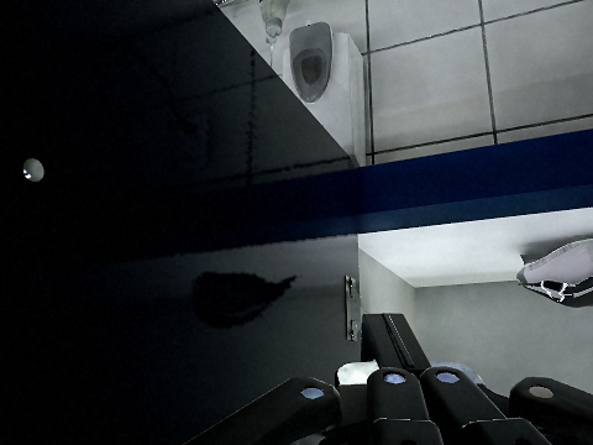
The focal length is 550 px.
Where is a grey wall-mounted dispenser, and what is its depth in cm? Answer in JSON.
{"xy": [315, 43], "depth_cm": 92.6}
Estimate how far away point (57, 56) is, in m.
0.215
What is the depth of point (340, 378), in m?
0.131
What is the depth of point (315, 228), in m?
0.447
